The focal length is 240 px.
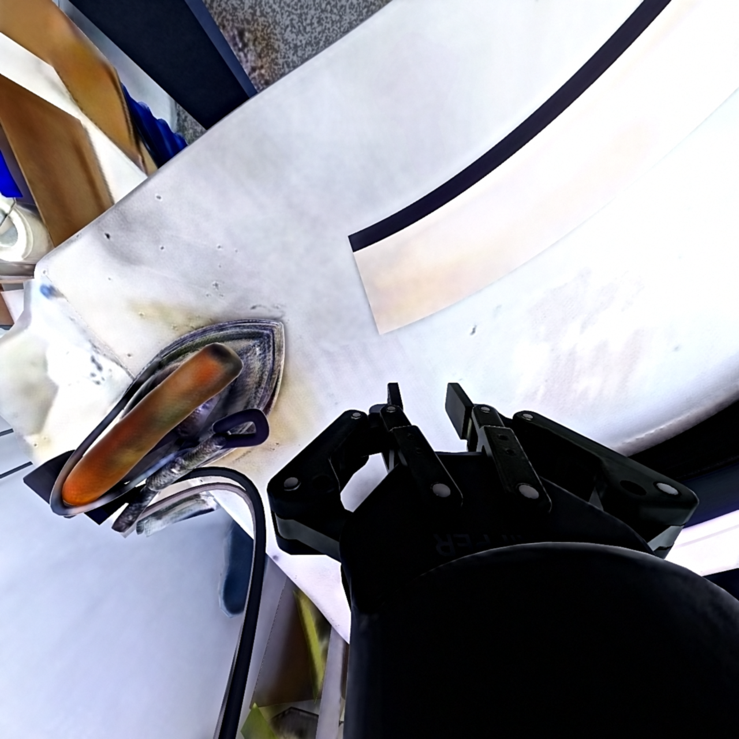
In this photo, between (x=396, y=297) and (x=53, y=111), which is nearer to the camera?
(x=396, y=297)

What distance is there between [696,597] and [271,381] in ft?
1.00

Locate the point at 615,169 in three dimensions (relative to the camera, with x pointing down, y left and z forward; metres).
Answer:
(-0.187, -0.230, 0.225)

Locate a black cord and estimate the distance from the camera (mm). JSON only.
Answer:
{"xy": [232, 723], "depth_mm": 172}

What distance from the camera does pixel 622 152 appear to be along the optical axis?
221 mm

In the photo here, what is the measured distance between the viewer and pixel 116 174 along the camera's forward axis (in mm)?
520

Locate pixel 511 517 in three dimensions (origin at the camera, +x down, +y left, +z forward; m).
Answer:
(0.043, -0.041, 0.070)

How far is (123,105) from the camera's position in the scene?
0.50m

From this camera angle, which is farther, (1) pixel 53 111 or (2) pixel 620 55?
(1) pixel 53 111

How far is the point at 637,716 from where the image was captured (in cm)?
2.3

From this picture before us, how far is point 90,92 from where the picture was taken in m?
0.49

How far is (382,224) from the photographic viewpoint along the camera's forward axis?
245mm

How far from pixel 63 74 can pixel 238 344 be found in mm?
763

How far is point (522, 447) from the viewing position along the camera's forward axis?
0.12 m

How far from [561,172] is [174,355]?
0.44 metres

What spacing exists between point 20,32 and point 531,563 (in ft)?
3.47

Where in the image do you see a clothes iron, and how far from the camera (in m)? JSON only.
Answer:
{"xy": [155, 430], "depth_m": 0.193}

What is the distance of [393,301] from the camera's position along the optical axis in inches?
10.55

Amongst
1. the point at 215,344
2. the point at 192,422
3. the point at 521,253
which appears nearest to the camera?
the point at 215,344
